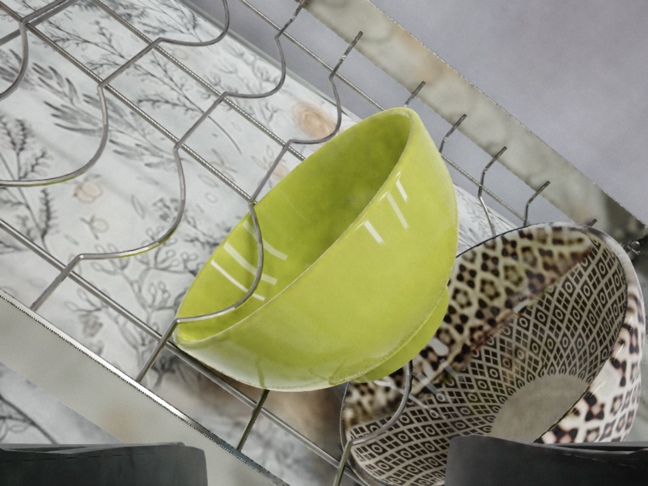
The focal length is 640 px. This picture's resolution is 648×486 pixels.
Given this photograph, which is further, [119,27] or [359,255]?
[119,27]

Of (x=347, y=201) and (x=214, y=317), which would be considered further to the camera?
(x=347, y=201)

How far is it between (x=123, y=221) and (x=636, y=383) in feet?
0.71

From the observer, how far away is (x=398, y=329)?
19.4cm

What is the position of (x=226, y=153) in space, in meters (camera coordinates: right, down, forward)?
(-0.054, -0.050, 0.358)

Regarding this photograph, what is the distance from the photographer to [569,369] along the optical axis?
0.26m

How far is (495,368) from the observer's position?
0.28 m

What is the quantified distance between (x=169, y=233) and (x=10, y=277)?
64 millimetres

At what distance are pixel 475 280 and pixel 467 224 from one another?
0.562 ft

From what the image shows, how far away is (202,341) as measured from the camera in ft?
0.63

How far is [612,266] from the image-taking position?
22.8 centimetres

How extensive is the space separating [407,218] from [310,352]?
0.156ft

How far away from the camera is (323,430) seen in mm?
282

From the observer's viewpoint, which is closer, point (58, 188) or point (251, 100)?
point (58, 188)

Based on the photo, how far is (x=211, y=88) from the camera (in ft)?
1.00

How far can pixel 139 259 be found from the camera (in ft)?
0.93

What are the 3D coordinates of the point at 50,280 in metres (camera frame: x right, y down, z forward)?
(-0.108, 0.015, 0.254)
